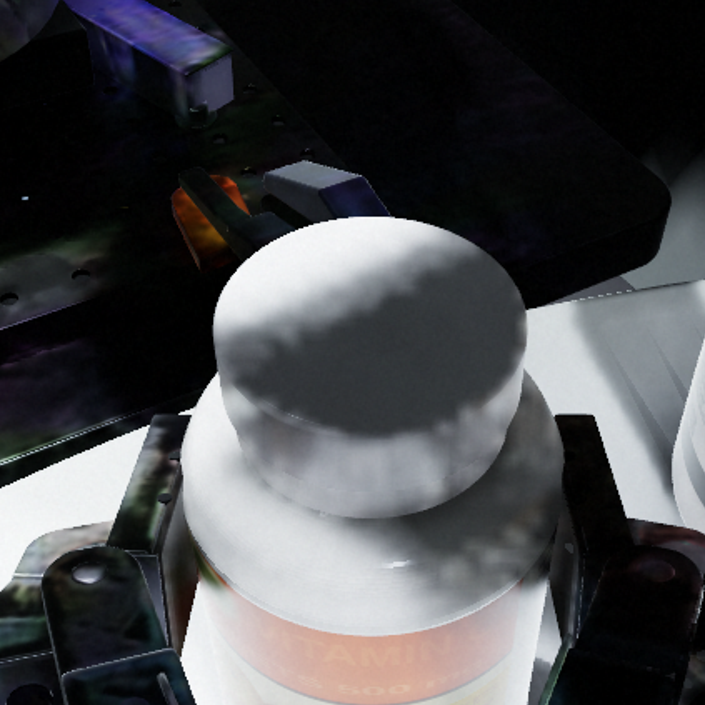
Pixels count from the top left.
What's the distance from my viewpoint to the spot at (27, 114), in cm? Roughly is fine.
48 centimetres
Give the depth of the spot at (542, 345) relative to the camera. (in cm) Roughly is fine.
28 centimetres
Camera distance of the spot at (682, 627), in cm? Roughly is fine.
13 centimetres
Estimate the depth separation of the spot at (379, 37) relative to the spot at (262, 509). (in cm) Roughly is fine.
40 centimetres
What's the z-distance of the spot at (472, 380) from the camera, in cm? Roughly is fine.
14 centimetres
does the spot at (407, 67) exceed 33 centimetres in distance from the camera
Yes
Between the spot at (262, 509) and the spot at (27, 114), what's the distance, in cm? Roughly is fine.
37 centimetres
